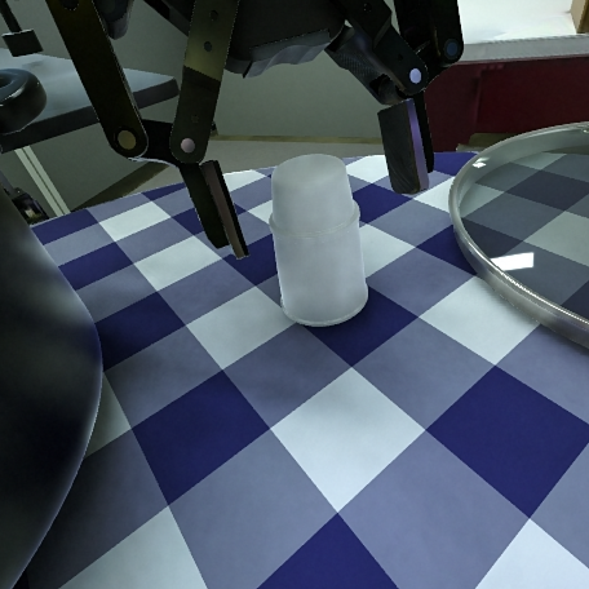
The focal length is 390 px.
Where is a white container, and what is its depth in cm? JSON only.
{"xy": [330, 296], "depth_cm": 17.7}
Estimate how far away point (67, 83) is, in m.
0.46
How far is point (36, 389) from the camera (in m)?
0.12
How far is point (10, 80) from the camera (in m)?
0.19
